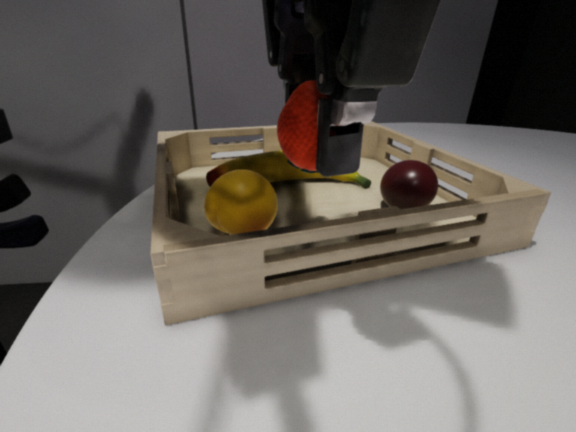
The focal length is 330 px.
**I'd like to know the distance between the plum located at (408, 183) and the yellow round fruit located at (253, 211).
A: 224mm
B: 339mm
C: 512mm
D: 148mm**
D: 148mm

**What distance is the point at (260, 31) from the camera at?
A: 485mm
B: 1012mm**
B: 1012mm

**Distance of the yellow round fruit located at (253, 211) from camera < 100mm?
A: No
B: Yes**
A: No

